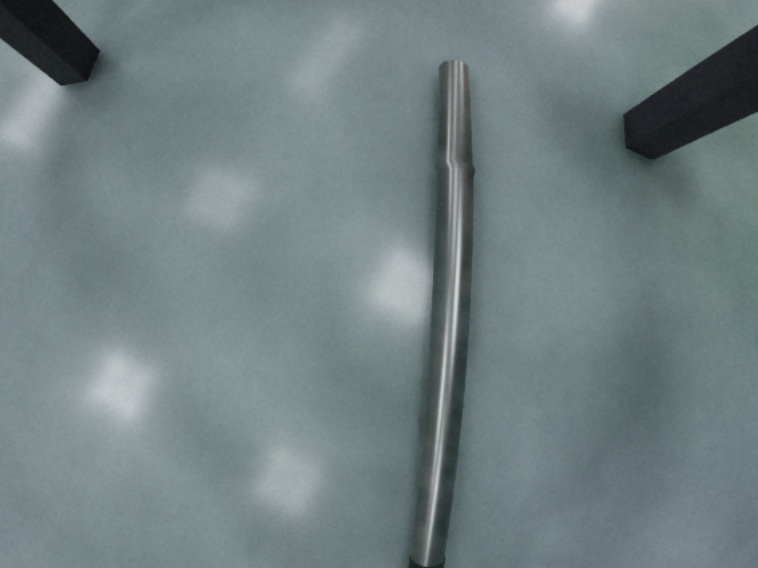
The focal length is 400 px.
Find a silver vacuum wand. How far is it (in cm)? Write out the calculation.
Pixel: (451, 408)
Opposite edges: (430, 312), (470, 315)
Size in the image = √((470 − 430)² + (315 − 312)²) = 40 px
Real size ≈ 3.1 cm
Distance from the camera = focal length × real size ÷ size in the image = 400 × 3.1 ÷ 40 = 31.0 cm
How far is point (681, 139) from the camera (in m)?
0.266
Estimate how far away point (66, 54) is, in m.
0.240
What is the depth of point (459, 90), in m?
0.284
